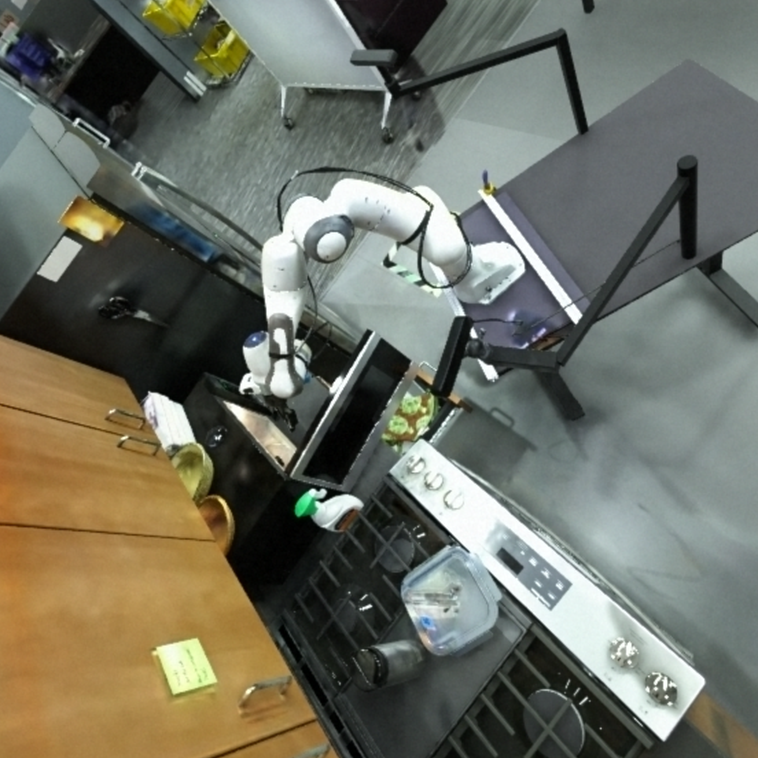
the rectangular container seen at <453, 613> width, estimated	21.6 centimetres
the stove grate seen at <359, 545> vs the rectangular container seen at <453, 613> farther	the stove grate
